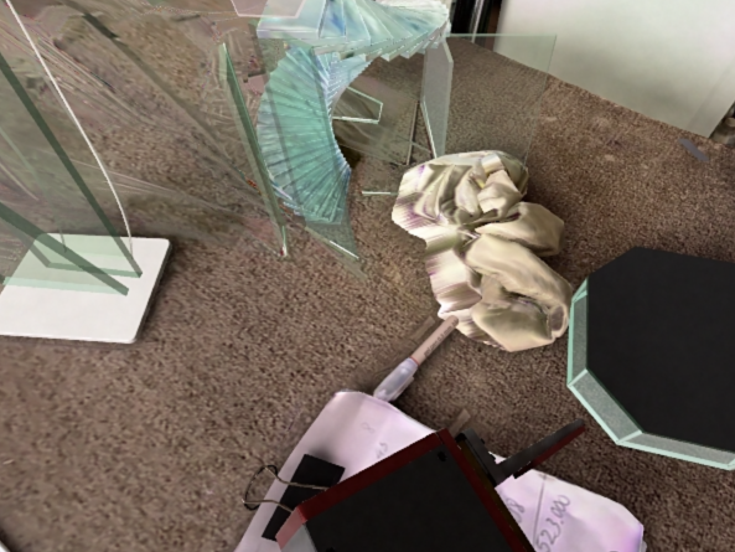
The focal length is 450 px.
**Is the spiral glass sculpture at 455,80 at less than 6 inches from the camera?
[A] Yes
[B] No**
[B]

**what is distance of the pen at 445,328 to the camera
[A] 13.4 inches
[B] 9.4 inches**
[A]

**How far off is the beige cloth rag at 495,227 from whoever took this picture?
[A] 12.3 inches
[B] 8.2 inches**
[A]

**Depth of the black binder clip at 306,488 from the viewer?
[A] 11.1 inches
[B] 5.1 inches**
[A]

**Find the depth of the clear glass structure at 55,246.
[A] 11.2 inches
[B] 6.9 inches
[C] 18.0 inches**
[A]

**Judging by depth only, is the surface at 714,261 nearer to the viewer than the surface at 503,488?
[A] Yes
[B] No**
[B]

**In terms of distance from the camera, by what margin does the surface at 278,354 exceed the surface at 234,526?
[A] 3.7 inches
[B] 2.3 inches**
[B]

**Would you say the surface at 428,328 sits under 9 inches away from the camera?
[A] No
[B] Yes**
[A]

